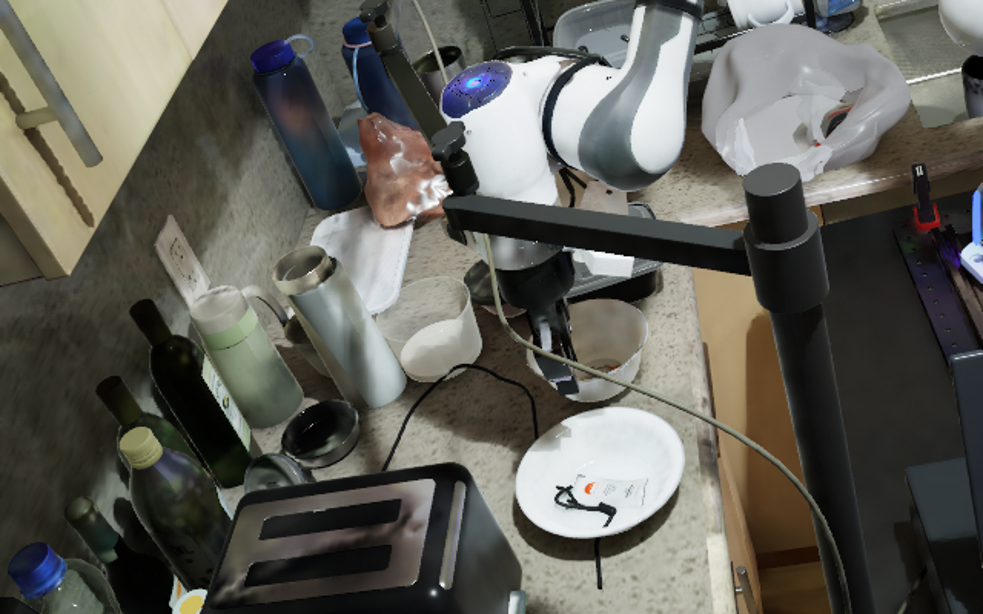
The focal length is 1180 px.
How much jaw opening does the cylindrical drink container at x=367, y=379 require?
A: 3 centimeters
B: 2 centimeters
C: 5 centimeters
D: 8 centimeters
D
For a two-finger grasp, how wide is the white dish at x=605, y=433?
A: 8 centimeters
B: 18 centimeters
B
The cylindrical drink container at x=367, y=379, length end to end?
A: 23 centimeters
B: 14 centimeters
A
